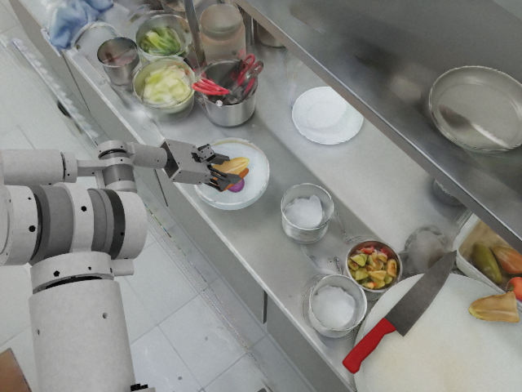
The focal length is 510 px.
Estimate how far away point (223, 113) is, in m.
1.350
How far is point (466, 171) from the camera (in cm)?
79.2
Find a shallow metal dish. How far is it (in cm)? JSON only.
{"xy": [483, 94], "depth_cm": 85.8}
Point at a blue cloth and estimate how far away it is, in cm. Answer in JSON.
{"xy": [66, 32], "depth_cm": 152.9}
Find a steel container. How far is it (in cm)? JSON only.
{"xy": [117, 67], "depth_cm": 137.6}
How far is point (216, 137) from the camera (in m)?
1.391
